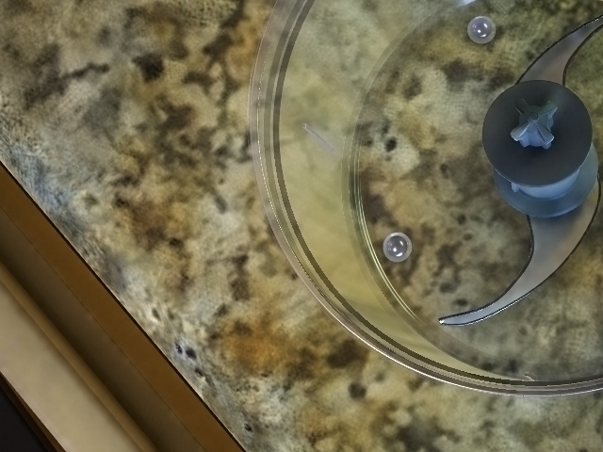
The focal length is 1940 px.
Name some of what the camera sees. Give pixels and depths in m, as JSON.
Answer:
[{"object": "food processor blade", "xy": [538, 141], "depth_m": 0.479}]

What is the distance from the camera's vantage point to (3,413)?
1420 millimetres

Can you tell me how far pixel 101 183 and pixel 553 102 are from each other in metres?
0.164

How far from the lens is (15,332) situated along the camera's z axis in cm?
62.2

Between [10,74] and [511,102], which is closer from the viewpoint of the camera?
[511,102]

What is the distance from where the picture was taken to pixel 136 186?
1.895ft

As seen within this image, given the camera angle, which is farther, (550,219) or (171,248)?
(171,248)

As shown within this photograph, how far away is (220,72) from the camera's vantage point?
578mm

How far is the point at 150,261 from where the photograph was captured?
574 millimetres

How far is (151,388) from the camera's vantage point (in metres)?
0.638

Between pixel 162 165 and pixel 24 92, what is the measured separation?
1.94 inches

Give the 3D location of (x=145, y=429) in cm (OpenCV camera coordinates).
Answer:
(-5.1, 6.7, 63.6)

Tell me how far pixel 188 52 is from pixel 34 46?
4.8cm

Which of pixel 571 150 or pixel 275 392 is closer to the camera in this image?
pixel 571 150

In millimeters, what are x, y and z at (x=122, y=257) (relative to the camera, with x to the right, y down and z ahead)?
(-53, 9, 575)

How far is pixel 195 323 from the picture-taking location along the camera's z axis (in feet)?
1.867

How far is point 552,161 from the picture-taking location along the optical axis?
48.4cm
